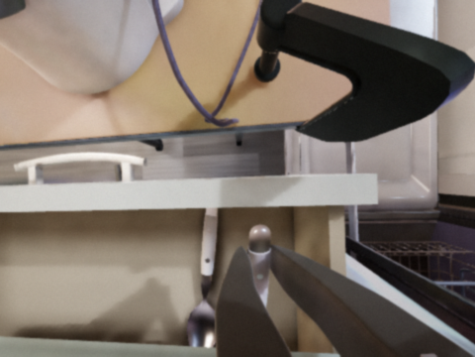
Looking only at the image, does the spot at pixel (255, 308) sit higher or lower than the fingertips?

The spot at pixel (255, 308) is lower in the image.

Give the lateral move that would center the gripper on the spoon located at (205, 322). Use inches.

Best guess: 1.3 inches to the left.

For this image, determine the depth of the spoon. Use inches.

It's 9.9 inches away.

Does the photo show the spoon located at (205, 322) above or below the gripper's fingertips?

The spoon located at (205, 322) appears below the gripper's fingertips in the photo.

